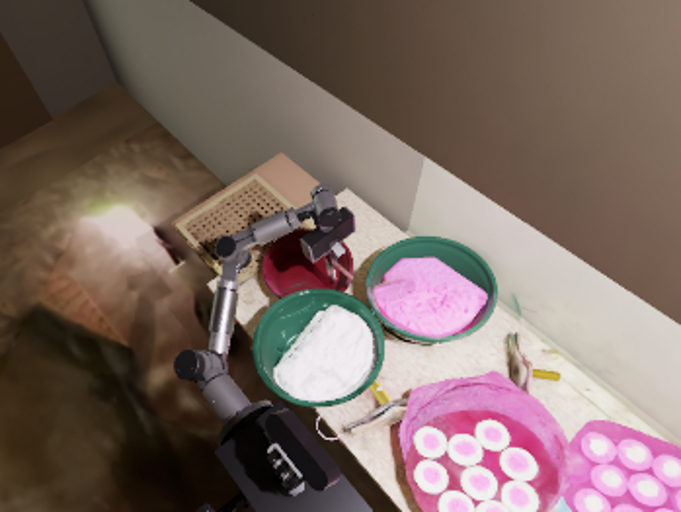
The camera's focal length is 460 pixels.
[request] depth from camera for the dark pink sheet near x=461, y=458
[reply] Approx. 1.20 metres.
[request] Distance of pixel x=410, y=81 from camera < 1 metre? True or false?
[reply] False.
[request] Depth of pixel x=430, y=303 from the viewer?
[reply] Approx. 1.47 metres.
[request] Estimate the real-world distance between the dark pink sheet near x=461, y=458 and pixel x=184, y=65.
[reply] Approx. 2.34 metres.
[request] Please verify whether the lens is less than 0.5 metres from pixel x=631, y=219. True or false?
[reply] False.
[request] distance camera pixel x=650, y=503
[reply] Approx. 1.23 metres.
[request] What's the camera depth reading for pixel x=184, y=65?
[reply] Approx. 2.53 metres.
